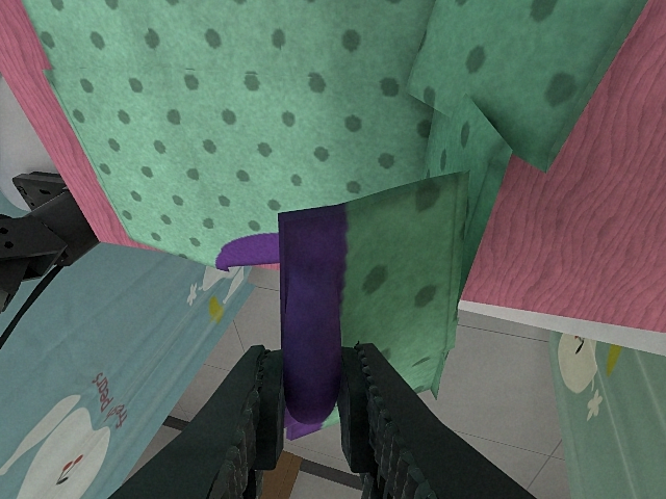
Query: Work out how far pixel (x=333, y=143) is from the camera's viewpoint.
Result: around 194 mm
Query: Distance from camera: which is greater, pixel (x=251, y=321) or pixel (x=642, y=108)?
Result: pixel (x=251, y=321)
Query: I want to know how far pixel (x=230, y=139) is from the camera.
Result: around 212 mm
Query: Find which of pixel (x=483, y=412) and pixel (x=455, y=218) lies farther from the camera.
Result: pixel (x=483, y=412)
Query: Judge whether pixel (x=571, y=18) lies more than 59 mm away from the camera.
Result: yep
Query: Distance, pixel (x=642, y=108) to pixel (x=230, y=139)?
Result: around 195 mm
